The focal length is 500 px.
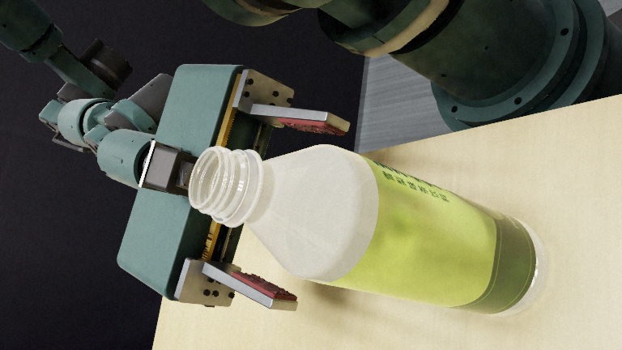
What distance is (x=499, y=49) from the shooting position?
371 millimetres

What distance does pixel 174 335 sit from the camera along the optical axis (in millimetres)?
635

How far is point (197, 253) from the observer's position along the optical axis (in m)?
0.31

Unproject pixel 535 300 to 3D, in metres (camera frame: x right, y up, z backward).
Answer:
(0.133, -0.074, -0.297)

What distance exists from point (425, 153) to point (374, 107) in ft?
4.07

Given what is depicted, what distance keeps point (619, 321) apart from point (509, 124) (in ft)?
0.46

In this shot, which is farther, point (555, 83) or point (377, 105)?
point (377, 105)

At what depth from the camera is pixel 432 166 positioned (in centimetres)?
38.5

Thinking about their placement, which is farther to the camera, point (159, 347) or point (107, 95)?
point (107, 95)

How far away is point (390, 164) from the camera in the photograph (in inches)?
16.57

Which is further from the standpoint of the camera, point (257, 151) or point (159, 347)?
point (159, 347)

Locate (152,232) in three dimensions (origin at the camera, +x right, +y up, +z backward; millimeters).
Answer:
(-103, -37, -328)

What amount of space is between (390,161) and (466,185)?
8.1 cm

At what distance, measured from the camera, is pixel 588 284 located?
0.28m

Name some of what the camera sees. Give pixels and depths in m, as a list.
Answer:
- bottle (413, 245): 0.223 m

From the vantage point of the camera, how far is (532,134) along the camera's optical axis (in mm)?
328

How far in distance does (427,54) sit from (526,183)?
0.12 metres

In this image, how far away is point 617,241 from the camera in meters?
0.27
